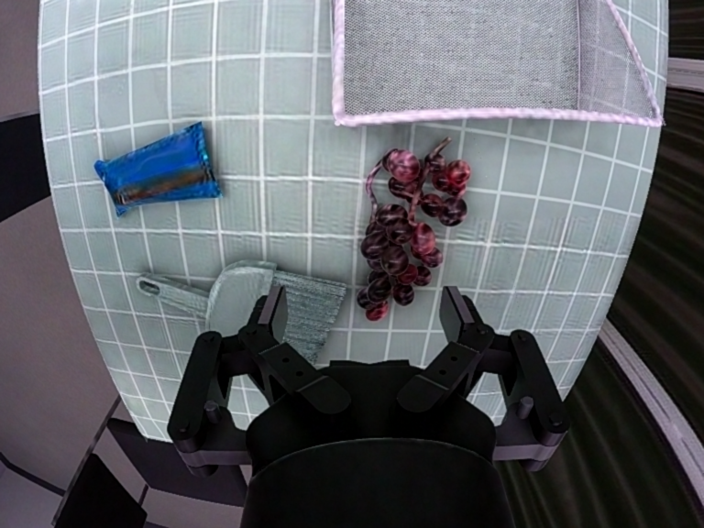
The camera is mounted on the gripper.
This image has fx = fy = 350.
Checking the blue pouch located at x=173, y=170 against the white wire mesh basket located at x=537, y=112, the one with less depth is the white wire mesh basket.
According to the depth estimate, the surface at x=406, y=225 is 25.3 centimetres from the camera.
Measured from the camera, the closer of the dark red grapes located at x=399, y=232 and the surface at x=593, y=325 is the dark red grapes located at x=399, y=232.
